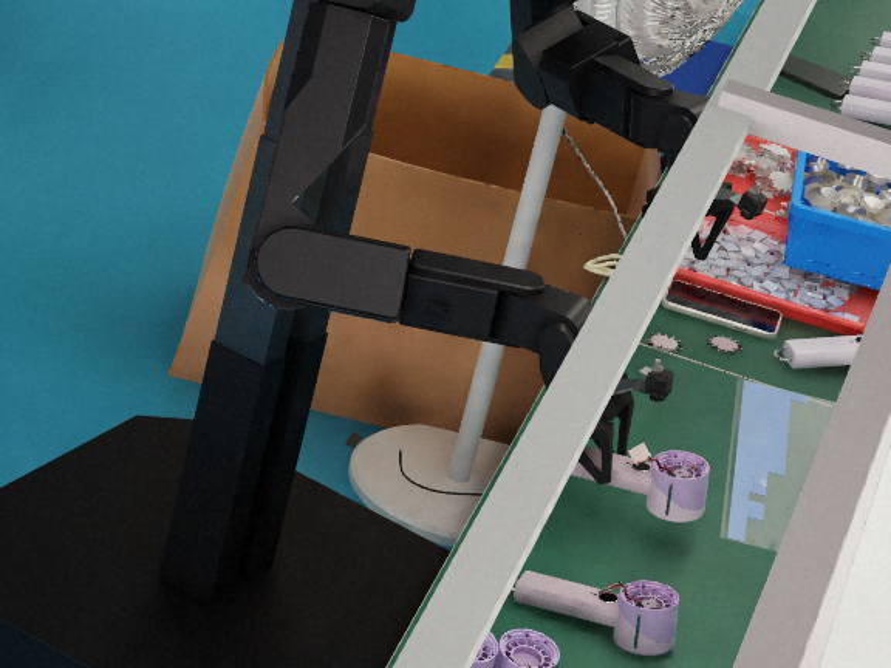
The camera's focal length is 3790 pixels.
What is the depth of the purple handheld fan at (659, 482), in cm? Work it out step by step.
True span ~ 11.0 cm
Edges: (611, 472), (706, 492)
Span in the image = sqrt((706 - 611)**2 + (492 - 472)**2) = 97 px
Depth = focal length * true span / span in the image = 3790 * 11.0 / 97 = 429.8 cm
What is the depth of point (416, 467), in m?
5.658
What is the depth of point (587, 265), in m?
4.840
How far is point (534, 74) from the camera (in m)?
4.801
